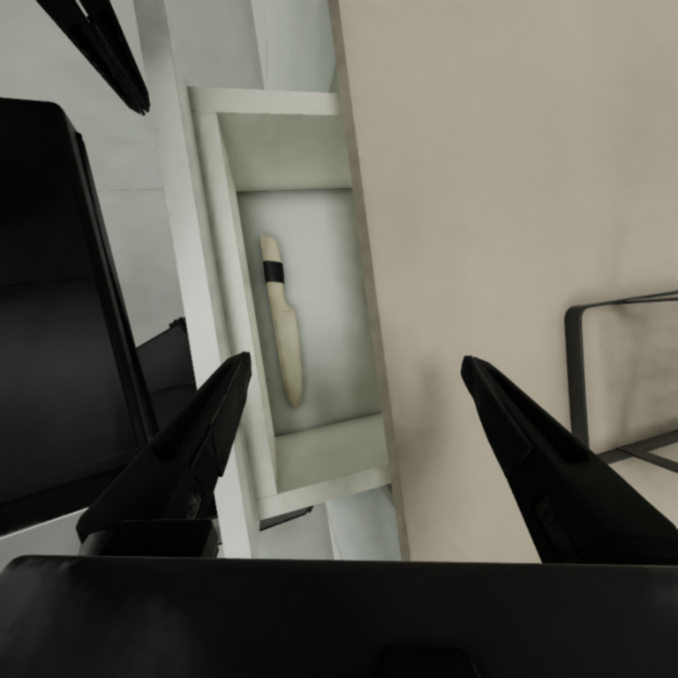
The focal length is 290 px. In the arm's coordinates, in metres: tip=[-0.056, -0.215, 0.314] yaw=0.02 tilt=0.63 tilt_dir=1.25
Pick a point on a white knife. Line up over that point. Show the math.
White knife: at (281, 318)
Spot straight below the gripper: (299, 341)
Error right in the image ≈ -0.022 m
Error up in the image ≈ 0.027 m
Image right, in the arm's axes = (cos(yaw), sin(yaw)) = (cos(0.02), sin(0.02)) = (1.000, 0.020)
Image up, in the arm's axes = (-sin(yaw), cos(yaw)) = (-0.020, 1.000)
Move = error right · image right + error up · image up = -0.022 · (1.000, 0.020) + 0.027 · (-0.020, 1.000) = (-0.023, 0.027) m
Goal = tip + move = (-0.056, -0.215) + (-0.023, 0.027) = (-0.079, -0.188) m
Distance to move = √((-0.023)² + 0.027²) = 0.035 m
Lined up already (within 0.02 m)? 0.035 ≥ 0.02, so no
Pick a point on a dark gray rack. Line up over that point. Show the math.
Dark gray rack: at (575, 315)
Spot straight below the gripper: (299, 341)
Error right in the image ≈ 0.172 m
Error up in the image ≈ 0.028 m
Image right, in the arm's axes = (cos(yaw), sin(yaw)) = (cos(0.02), sin(0.02)) = (1.000, 0.020)
Image up, in the arm's axes = (-sin(yaw), cos(yaw)) = (-0.020, 1.000)
Move = error right · image right + error up · image up = 0.172 · (1.000, 0.020) + 0.028 · (-0.020, 1.000) = (0.171, 0.031) m
Goal = tip + move = (-0.056, -0.215) + (0.171, 0.031) = (0.115, -0.184) m
Distance to move = √(0.171² + 0.031²) = 0.174 m
Lined up already (within 0.02 m)? 0.174 ≥ 0.02, so no
